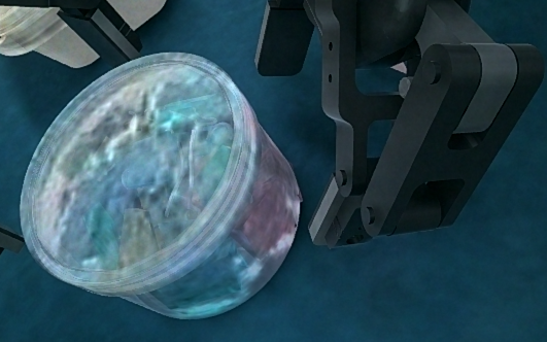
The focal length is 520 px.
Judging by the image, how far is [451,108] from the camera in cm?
11.0

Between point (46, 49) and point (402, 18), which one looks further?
point (46, 49)

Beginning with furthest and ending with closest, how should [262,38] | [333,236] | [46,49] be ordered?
[46,49] > [262,38] > [333,236]

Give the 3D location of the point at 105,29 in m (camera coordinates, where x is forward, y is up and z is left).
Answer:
(0.216, 0.058, 0.069)

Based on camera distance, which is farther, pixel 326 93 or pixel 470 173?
pixel 326 93

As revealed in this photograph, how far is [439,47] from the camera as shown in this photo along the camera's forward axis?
10.7cm

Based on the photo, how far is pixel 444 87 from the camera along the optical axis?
0.350 ft

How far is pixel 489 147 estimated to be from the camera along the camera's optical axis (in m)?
0.124

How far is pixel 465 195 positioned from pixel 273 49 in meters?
0.126

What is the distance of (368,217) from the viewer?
5.56 inches

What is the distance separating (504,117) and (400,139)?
2.4 cm

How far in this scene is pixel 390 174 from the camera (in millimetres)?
131

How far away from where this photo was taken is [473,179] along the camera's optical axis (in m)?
0.133

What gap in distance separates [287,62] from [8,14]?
6.36 inches

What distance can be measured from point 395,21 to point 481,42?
0.023 m

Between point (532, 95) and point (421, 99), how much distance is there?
0.081 feet

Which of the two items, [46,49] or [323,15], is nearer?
[323,15]

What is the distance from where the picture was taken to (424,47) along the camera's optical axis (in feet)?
0.410

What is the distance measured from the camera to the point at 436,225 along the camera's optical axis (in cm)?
14.4

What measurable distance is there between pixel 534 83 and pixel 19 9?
10.72 inches

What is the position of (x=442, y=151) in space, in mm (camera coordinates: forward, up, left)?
(121, 4, -40)

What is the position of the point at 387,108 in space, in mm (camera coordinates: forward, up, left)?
(151, 18, -34)

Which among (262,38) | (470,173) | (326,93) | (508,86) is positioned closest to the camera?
(508,86)
